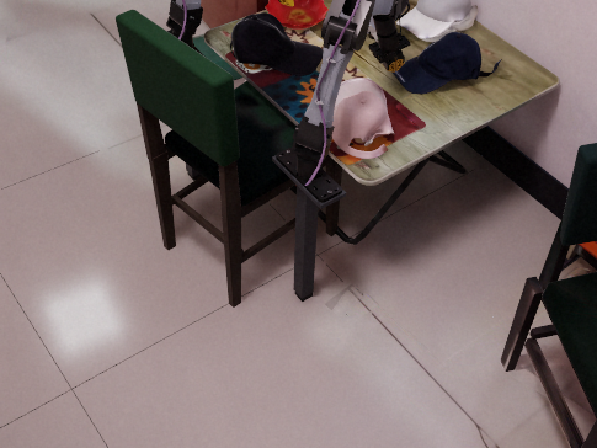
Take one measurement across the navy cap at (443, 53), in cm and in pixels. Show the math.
True size: about 12.8 cm
Edge pixels: (439, 39), (451, 79)
Size in the image = sqrt((451 - 439)^2 + (79 - 39)^2) = 42 px
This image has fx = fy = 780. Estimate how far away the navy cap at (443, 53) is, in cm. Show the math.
Depth = focal length * true size / size in the image = 780 * 12.8 / 42 = 237.7 cm
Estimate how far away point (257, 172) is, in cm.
206.0
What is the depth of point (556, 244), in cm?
185.2
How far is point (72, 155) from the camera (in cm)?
262.8
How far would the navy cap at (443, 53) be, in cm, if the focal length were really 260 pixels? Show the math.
Depth = focal length * true size / size in the image = 260 * 12.8 / 42 = 79.2 cm
